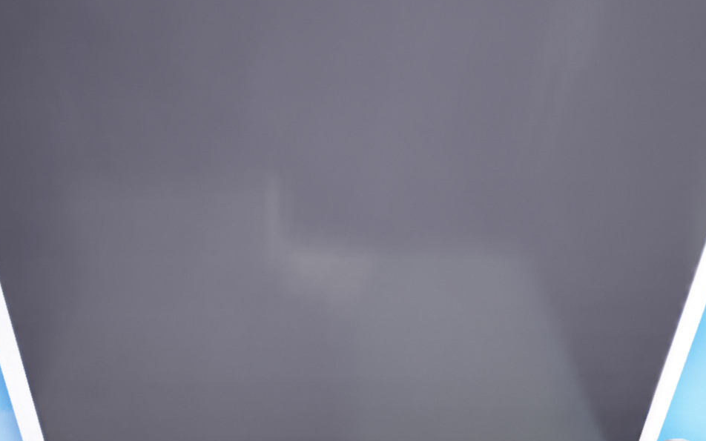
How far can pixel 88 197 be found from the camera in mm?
81

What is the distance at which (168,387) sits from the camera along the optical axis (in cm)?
9.6

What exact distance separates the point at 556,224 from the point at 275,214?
0.092 ft

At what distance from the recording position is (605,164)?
81 millimetres

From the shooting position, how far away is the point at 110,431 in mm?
100

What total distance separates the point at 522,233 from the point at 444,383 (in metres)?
0.022

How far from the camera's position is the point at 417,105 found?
0.077 metres

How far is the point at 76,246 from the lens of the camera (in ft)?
0.276

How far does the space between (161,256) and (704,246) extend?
0.055 m

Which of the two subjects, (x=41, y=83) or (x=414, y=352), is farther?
(x=414, y=352)

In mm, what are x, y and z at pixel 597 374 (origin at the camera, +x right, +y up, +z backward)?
(28, -18, -98)

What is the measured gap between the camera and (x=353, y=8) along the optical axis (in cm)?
7.1

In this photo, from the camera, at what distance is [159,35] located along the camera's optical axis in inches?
2.82

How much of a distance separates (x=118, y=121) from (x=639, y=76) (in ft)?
0.153

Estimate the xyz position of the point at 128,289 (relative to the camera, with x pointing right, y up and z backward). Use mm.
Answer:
(-23, -7, -88)

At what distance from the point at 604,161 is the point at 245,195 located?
1.35 inches

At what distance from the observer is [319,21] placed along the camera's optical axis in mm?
72

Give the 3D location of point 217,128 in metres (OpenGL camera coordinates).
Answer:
(-0.012, 0.008, -0.077)

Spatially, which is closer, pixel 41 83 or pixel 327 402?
pixel 41 83

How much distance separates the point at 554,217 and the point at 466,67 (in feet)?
0.064
